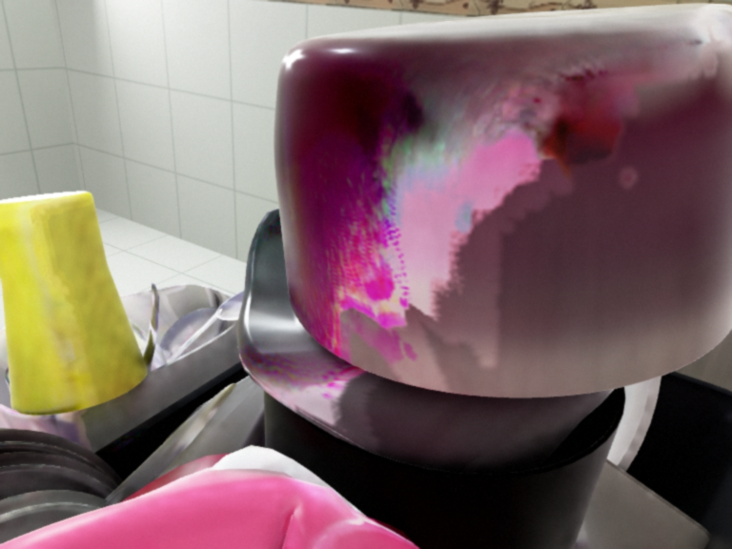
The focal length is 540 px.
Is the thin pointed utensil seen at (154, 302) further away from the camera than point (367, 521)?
Yes.
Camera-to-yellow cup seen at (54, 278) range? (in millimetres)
316
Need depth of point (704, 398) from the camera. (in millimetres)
422
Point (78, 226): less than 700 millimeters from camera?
Yes.
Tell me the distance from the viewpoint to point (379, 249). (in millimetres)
157
